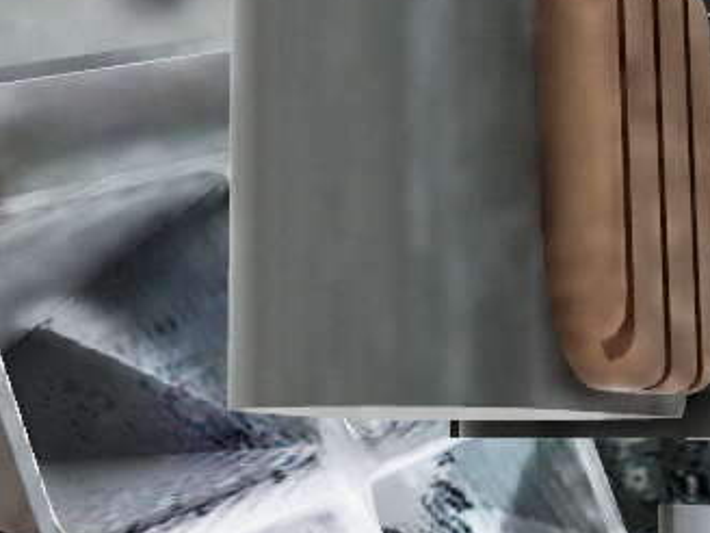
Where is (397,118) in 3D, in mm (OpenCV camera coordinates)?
(1, -5, 44)

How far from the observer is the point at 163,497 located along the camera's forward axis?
10.4cm

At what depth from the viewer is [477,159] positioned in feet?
0.146

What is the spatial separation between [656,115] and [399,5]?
13 millimetres

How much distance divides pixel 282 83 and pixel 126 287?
77 millimetres

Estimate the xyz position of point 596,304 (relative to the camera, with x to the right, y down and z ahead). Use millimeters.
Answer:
(8, 1, 46)

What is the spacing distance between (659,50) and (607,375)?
1.3 cm

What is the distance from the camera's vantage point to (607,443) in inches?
6.06

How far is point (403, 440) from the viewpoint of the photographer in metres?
0.113

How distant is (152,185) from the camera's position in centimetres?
10.5

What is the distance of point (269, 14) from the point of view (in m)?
0.046

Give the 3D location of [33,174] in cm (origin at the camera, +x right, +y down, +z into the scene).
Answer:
(-2.3, -0.7, 9.8)

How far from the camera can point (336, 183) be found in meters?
0.044

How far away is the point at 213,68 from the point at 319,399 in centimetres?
7.1

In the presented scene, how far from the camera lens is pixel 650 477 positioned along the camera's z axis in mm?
151

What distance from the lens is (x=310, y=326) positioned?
44 mm
